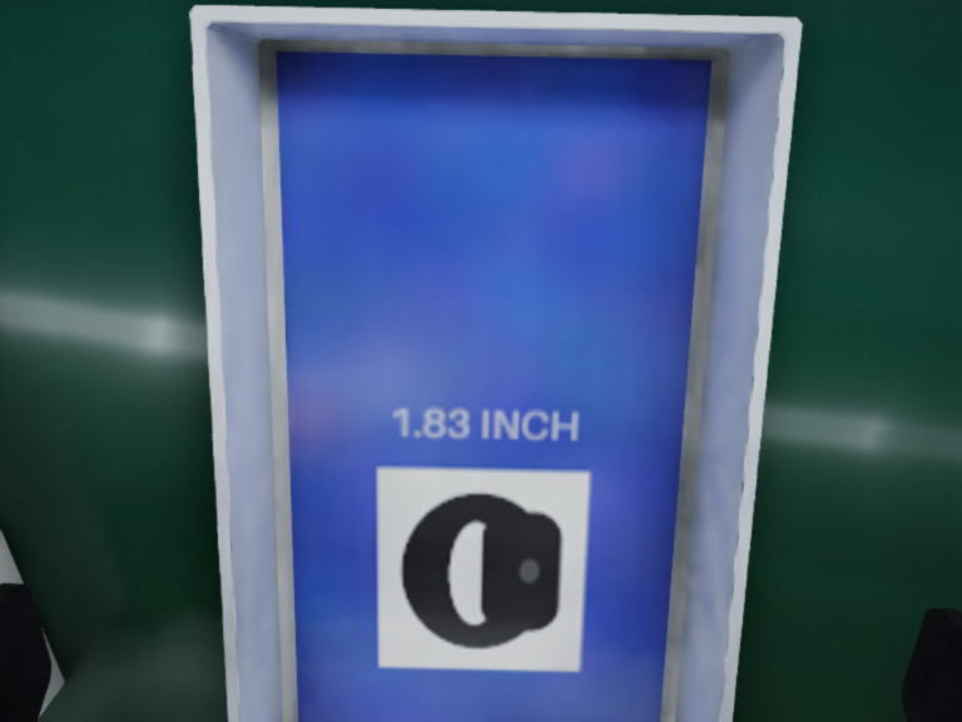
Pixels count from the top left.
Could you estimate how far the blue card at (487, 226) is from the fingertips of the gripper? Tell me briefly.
It's 58mm.
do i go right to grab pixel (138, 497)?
no
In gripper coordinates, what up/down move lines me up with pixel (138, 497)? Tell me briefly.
It's 13mm down.
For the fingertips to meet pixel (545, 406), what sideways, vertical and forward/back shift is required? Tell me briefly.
Move 10mm to the right, 5mm up and 43mm forward.
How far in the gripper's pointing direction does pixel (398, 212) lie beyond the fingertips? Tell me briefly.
Pixel (398, 212) is 49mm ahead.
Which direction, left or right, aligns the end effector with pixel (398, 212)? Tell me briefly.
From what I can see, left.
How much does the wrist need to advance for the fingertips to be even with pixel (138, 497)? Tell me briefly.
Around 42mm to go.
